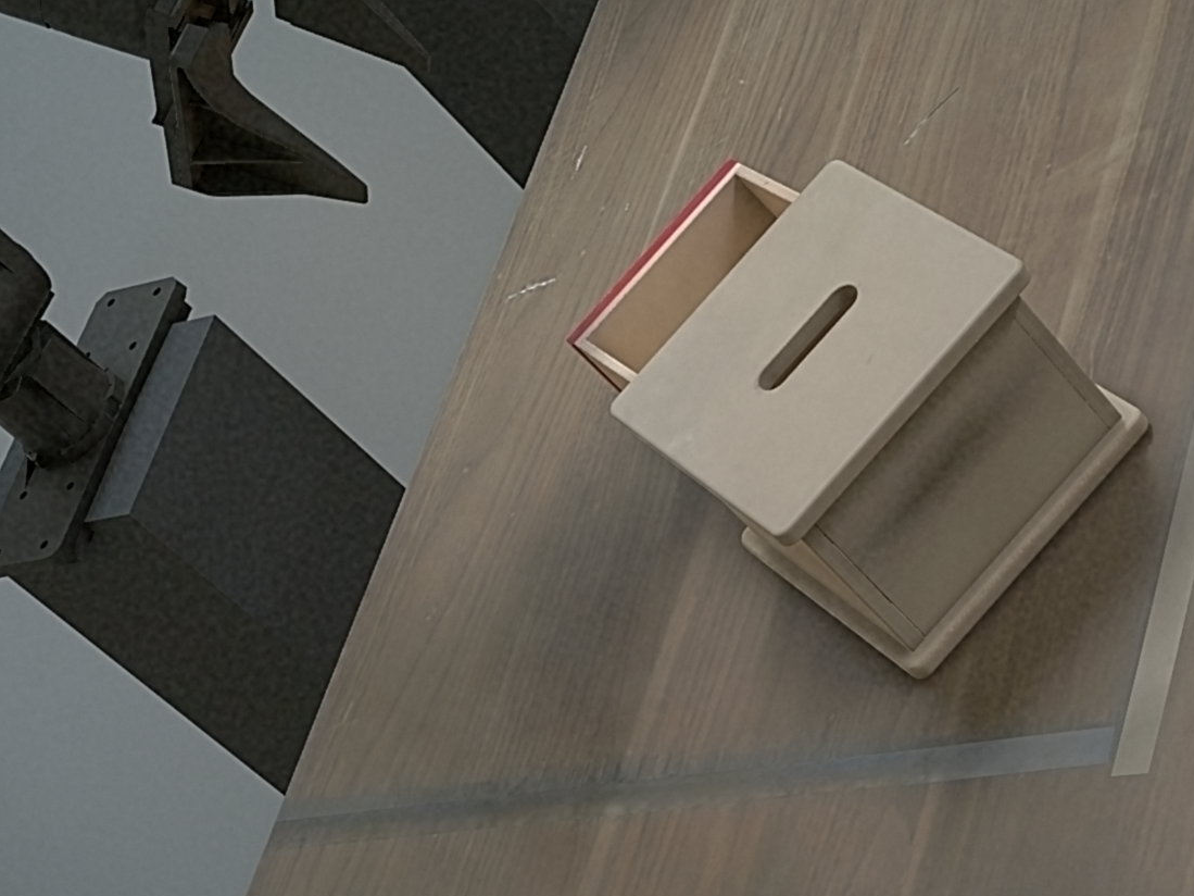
What's the actual width of the wooden box at (919, 538)?
0.18 metres
How far does the wooden box at (919, 538) lie from the point of view of this shot?
1.39 metres
